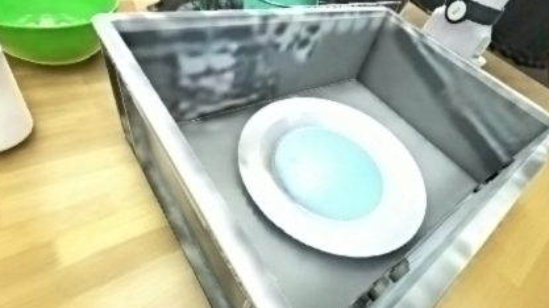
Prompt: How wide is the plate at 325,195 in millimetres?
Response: 223 mm.

